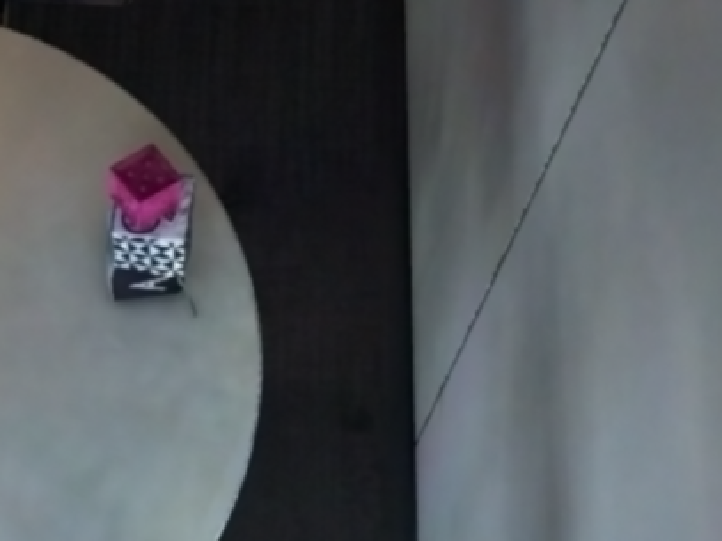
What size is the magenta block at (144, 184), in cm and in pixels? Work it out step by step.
True span: about 7.2 cm
Opposite edges: (127, 157), (163, 214)
Apparent span = sqrt((163 - 127)^2 + (214 - 157)^2) = 67 px
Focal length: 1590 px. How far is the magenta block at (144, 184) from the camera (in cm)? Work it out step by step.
Depth = focal length * true span / apparent span = 1590 * 7.2 / 67 = 170.9 cm
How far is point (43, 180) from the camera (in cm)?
185.9
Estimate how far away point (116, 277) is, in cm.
174.6
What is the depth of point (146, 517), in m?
1.715
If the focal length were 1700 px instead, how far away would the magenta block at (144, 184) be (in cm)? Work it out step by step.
Depth = focal length * true span / apparent span = 1700 * 7.2 / 67 = 182.7 cm
